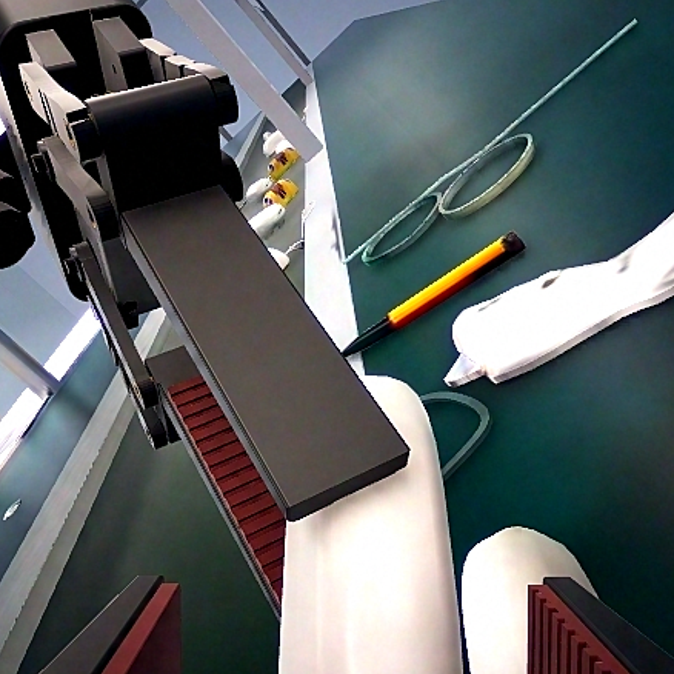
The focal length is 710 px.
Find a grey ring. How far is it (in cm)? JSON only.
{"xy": [507, 145], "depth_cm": 53.5}
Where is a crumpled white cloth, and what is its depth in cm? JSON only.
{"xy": [551, 302], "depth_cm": 32.1}
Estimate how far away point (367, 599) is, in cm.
10.7
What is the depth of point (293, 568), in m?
0.128
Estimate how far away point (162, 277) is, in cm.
13.6
